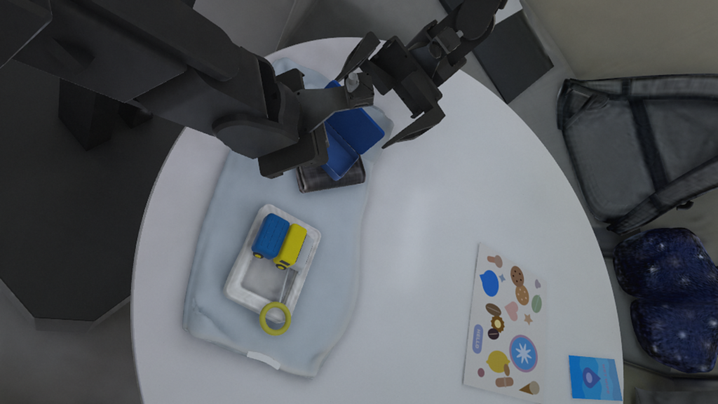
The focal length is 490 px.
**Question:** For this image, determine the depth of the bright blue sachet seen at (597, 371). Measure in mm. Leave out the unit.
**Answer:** 796

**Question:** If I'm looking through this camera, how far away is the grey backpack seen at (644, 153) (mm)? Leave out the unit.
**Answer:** 1303

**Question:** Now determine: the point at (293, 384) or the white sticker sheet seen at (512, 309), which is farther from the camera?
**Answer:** white sticker sheet seen at (512, 309)

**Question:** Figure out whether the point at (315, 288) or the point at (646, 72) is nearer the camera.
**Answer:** point at (315, 288)

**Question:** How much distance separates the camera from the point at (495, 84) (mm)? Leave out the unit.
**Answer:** 1278

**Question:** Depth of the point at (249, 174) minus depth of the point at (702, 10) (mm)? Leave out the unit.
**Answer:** -744

